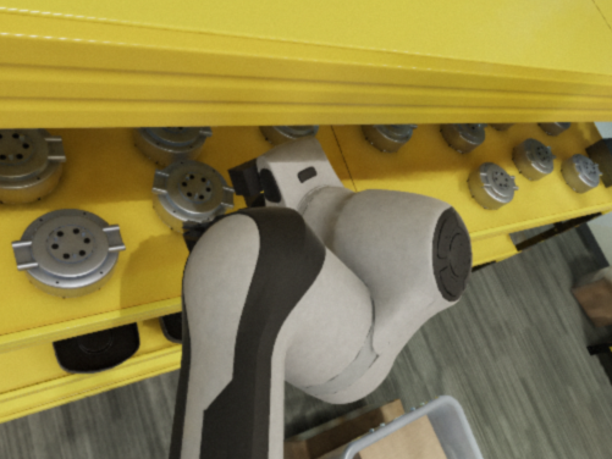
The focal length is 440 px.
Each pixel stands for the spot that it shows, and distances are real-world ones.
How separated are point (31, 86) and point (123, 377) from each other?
122.1 centimetres

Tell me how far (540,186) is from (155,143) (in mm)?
846

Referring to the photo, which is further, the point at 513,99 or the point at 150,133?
the point at 150,133

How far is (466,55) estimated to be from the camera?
0.258m

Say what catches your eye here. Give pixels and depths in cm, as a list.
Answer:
- grey metal cylinder (1, 162): 48.9 cm

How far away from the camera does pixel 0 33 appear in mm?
142

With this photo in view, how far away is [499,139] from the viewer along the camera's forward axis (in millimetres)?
999

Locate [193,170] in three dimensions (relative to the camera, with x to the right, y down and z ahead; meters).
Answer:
(-0.145, -0.076, 0.583)

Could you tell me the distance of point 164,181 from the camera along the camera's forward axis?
1.849 feet

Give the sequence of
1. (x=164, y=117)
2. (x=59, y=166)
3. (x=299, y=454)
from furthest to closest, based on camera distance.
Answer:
(x=299, y=454) > (x=59, y=166) > (x=164, y=117)

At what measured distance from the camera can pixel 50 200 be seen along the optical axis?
1.764 ft

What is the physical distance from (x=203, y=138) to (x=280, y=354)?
443 millimetres

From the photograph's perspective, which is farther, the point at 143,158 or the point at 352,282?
the point at 143,158

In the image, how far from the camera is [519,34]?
0.301 m

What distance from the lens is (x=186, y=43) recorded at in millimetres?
172

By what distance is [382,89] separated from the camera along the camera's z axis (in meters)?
0.241

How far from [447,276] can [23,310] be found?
0.439 m

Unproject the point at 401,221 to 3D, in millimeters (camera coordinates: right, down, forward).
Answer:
(69, -5, 312)
